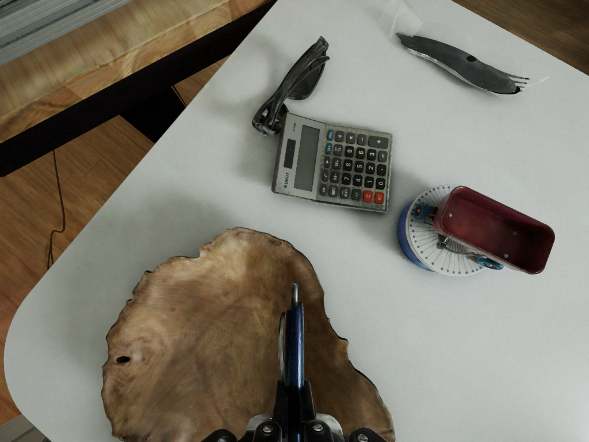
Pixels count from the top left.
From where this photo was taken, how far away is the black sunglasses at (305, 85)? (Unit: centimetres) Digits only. 30.9
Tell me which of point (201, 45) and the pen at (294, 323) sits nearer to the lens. pen at (294, 323)
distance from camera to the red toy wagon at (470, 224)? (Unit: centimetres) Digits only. 22.8
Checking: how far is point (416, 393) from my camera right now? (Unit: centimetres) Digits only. 25.8
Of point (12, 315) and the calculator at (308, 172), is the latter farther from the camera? No.
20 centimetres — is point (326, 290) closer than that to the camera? No.
